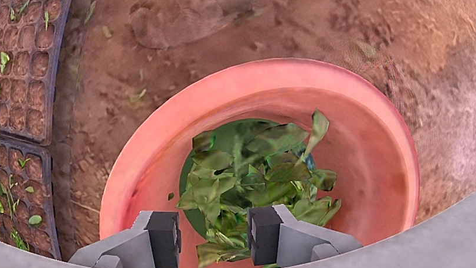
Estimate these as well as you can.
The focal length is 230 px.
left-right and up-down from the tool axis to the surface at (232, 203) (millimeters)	right: 20 / down: 39
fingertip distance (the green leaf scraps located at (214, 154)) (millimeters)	97
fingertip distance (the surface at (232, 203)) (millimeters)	111
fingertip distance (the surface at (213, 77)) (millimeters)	65
